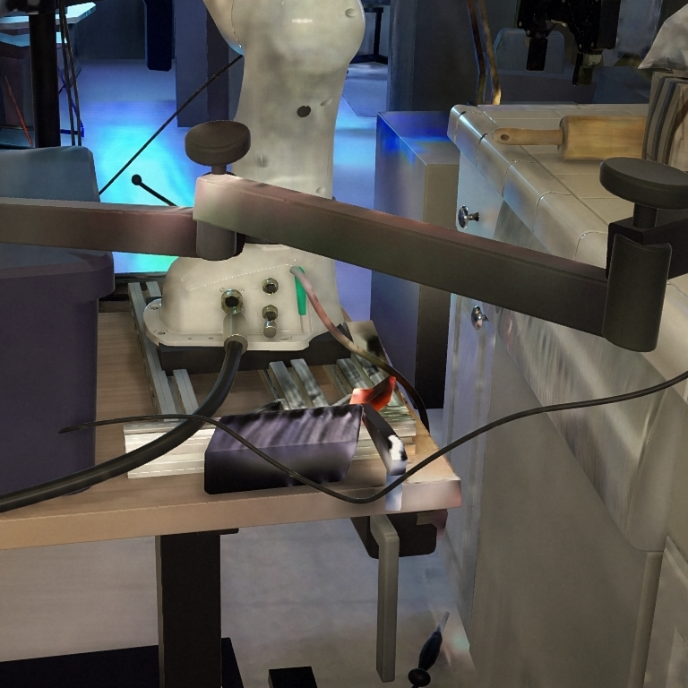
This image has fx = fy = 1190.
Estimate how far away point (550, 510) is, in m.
1.401
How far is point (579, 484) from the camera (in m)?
1.291
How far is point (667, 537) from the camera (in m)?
1.072
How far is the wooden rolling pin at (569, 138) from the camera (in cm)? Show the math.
Actual size ≈ 5.6 cm
Opposite edges: (569, 114), (569, 159)
Size in the image = 159 - 114 = 45 px
Distance from the camera = focal length × actual size / size in the image = 1190 × 5.6 / 45 = 148.1 cm
